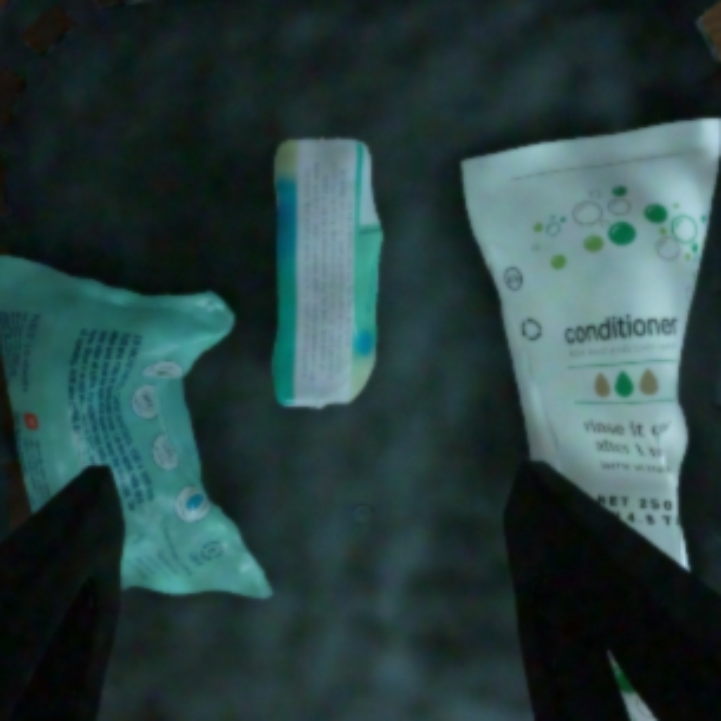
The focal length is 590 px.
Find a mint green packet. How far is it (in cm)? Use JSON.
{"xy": [93, 358], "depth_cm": 16.4}
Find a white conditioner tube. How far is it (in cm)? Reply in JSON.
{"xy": [608, 348], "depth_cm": 17.0}
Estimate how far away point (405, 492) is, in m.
0.21
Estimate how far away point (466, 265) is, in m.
0.21
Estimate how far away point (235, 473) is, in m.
0.22
